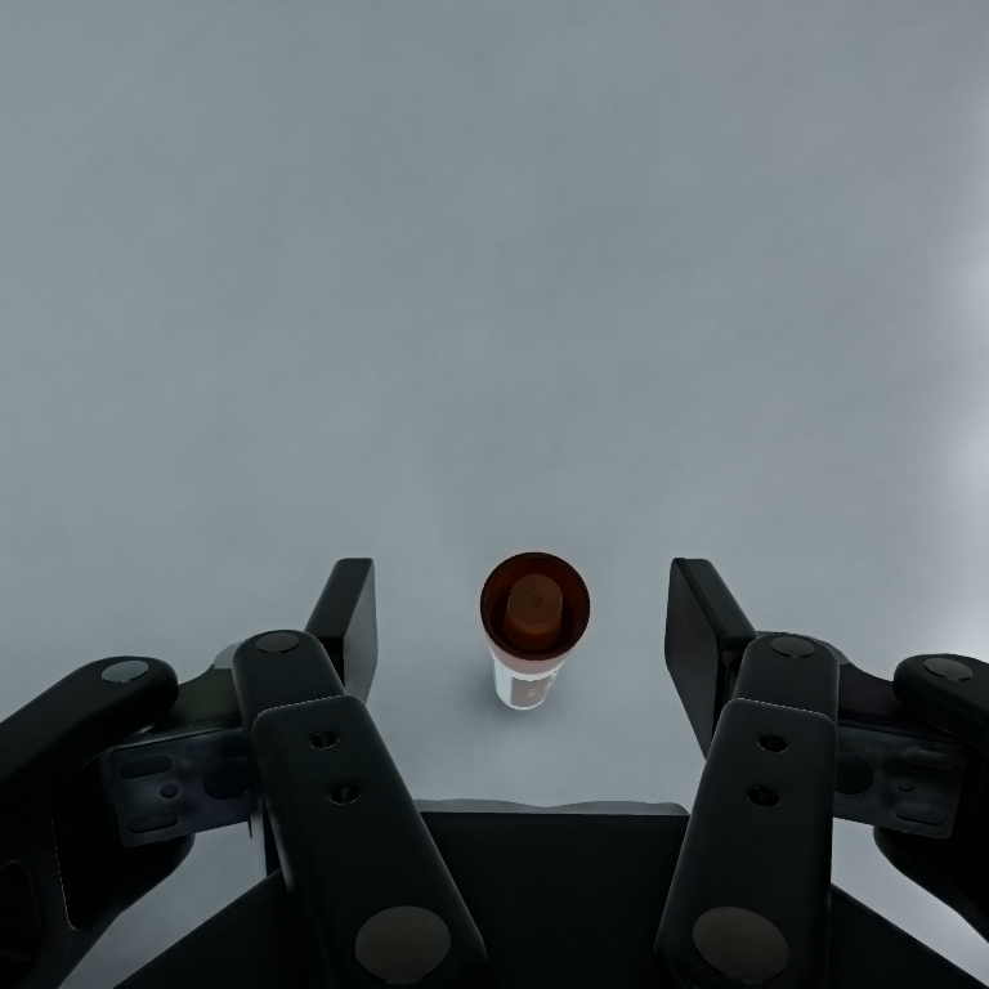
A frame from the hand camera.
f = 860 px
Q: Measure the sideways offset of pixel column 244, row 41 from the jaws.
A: 108 millimeters left
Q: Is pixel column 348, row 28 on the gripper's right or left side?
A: left
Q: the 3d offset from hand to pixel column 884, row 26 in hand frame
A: 155 millimeters right; 153 millimeters up; 239 millimeters forward
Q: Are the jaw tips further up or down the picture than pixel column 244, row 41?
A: down
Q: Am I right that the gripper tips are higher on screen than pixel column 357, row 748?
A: yes
